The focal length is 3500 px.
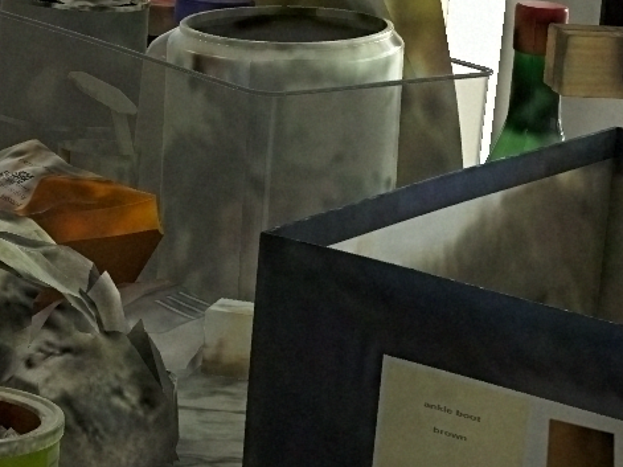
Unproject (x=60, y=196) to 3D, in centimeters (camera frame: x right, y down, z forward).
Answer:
(-11.7, -1.7, 163.2)

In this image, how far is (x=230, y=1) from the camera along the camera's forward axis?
5.698 ft

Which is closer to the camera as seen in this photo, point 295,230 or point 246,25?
point 295,230

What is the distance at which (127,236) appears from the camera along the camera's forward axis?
5.428ft

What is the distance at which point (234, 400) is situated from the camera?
154.4 cm

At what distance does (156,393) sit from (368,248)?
0.11 meters

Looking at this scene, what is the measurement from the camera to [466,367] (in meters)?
1.28

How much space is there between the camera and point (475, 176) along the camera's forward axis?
1472 mm

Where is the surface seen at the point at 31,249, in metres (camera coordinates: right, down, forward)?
(-0.118, 0.007, 1.474)

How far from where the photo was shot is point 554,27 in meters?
1.41

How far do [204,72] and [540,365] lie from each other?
16.26 inches

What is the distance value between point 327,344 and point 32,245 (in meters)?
0.21

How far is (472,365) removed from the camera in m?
1.28

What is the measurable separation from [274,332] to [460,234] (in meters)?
0.17

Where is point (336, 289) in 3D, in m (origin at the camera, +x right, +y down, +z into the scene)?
(0.009, 0.021, 1.309)

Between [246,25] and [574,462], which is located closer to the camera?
[574,462]

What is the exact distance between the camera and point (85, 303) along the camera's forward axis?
1459 mm

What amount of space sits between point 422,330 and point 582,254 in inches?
11.44

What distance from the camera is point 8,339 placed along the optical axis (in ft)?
4.68

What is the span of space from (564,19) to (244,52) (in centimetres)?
16.0
